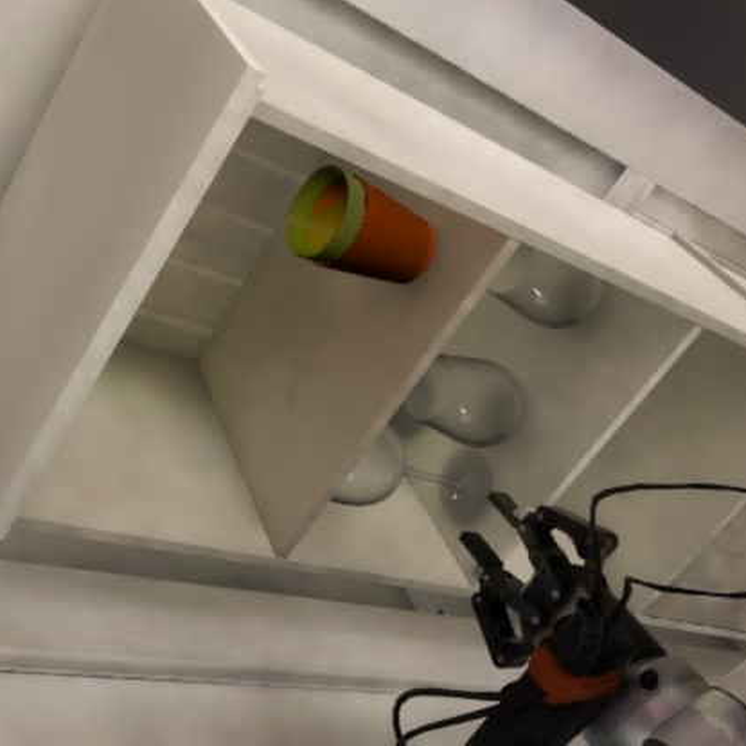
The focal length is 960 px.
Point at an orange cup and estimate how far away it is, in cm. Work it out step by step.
Pixel: (398, 248)
Endpoints: (366, 276), (398, 201)
Size in pixels = sqrt((398 - 366)**2 + (276 - 201)**2) = 82 px
Real size ~ 6.4 cm
Distance from the camera = focal length * real size / size in pixels = 960 * 6.4 / 82 = 74.9 cm
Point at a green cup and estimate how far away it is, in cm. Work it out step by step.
Pixel: (311, 218)
Endpoints: (305, 258), (348, 172)
Size in pixels = sqrt((348 - 305)**2 + (258 - 172)**2) = 96 px
Real size ~ 7.7 cm
Distance from the camera = focal length * real size / size in pixels = 960 * 7.7 / 96 = 77.0 cm
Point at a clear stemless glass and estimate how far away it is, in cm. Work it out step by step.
Pixel: (482, 417)
Endpoints: (449, 436), (488, 360)
Size in pixels = sqrt((488 - 449)**2 + (436 - 360)**2) = 85 px
Real size ~ 8.6 cm
Distance from the camera = focal length * real size / size in pixels = 960 * 8.6 / 85 = 97.1 cm
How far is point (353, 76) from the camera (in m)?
0.859
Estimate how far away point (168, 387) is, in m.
0.974
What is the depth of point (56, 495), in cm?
75.0
